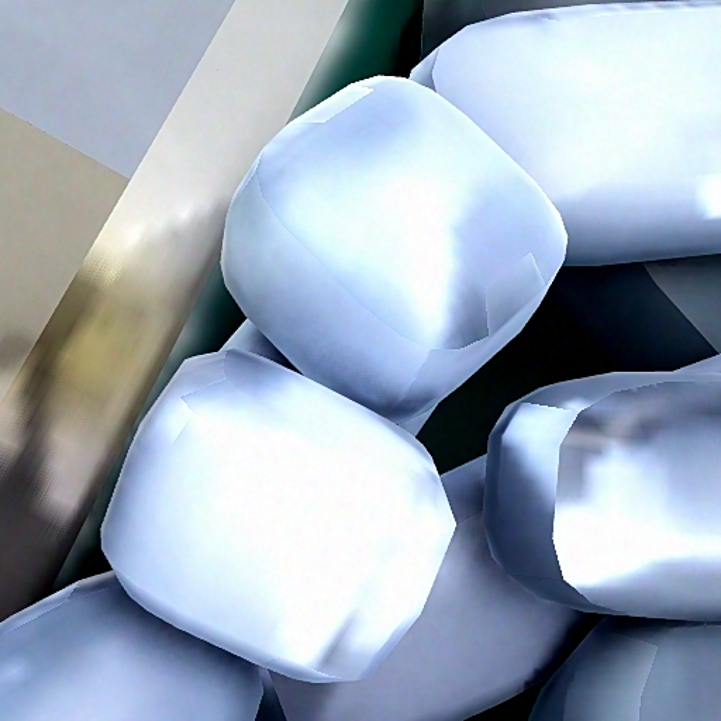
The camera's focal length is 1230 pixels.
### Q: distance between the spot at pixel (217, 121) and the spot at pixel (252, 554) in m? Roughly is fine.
0.24 meters.

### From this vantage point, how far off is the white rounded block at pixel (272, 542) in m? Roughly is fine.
0.30 meters.

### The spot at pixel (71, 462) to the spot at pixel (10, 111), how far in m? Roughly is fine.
0.14 meters.

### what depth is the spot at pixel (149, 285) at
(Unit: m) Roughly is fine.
0.45 meters.

